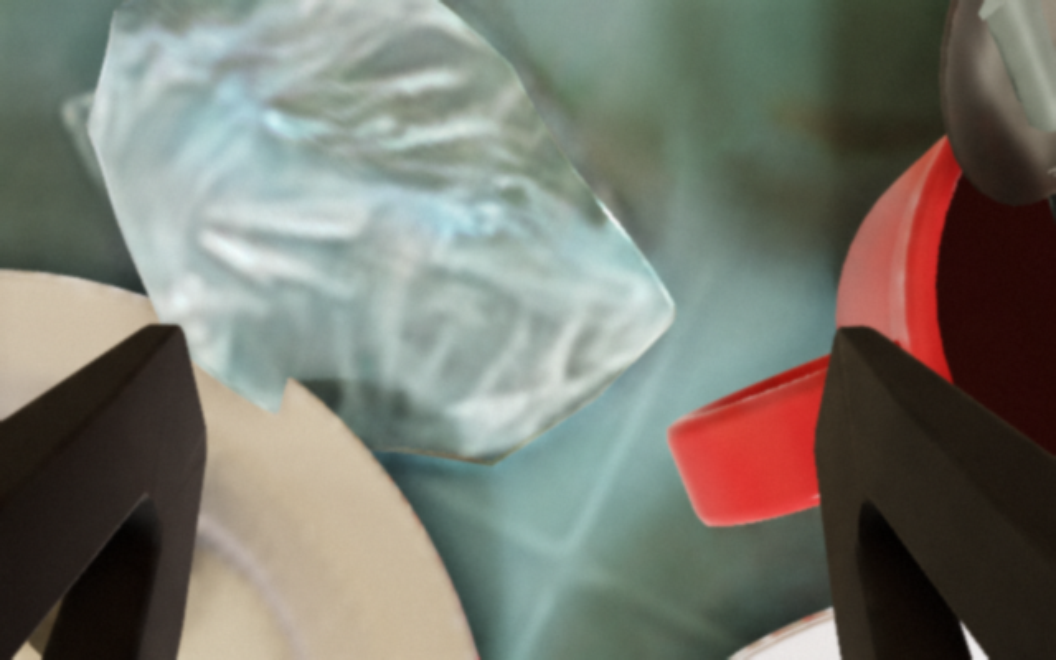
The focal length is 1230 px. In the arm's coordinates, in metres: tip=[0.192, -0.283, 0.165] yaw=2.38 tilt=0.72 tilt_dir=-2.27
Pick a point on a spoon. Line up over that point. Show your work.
Spoon: at (1027, 162)
Going straight down, the gripper lands at: (561, 373)
Error right in the image ≈ 0.069 m
Error up in the image ≈ 0.032 m
Image right, in the arm's axes = (cos(yaw), sin(yaw)) = (cos(2.38), sin(2.38)) = (-0.724, 0.690)
Image up, in the arm's axes = (-sin(yaw), cos(yaw)) = (-0.690, -0.724)
Move = error right × image right + error up × image up = 0.069 × (-0.724, 0.690) + 0.032 × (-0.690, -0.724) = (-0.072, 0.024) m
Target = tip + move = (0.192, -0.283) + (-0.072, 0.024) = (0.120, -0.259) m
Distance to move = √((-0.072)² + 0.024²) = 0.076 m
Lined up already (within 0.02 m)? 0.076 ≥ 0.02, so no
